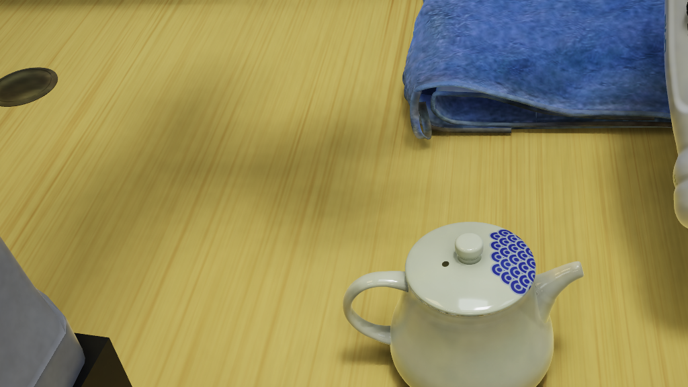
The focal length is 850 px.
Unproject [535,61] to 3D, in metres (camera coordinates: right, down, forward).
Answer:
(0.138, -0.095, 0.617)

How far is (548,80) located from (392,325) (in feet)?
0.821

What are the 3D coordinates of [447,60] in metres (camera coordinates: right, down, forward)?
(0.074, -0.095, 0.610)

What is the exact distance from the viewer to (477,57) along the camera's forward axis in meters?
0.615

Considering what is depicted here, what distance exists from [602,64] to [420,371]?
305 millimetres

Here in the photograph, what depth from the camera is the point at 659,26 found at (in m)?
0.637

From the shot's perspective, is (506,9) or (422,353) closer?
(422,353)

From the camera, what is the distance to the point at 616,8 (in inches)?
25.78

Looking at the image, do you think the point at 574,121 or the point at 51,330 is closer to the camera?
the point at 51,330

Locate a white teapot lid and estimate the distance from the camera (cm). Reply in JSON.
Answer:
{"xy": [481, 273], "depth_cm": 40.4}

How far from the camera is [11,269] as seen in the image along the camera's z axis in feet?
0.778

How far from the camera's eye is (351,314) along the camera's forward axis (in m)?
0.439

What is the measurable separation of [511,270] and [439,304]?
0.128 feet

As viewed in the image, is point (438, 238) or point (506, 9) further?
point (506, 9)

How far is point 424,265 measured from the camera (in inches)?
16.35

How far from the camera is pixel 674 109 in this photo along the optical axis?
16.59 inches

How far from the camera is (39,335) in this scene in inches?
9.66

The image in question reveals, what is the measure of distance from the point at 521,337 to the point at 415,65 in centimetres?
27.1
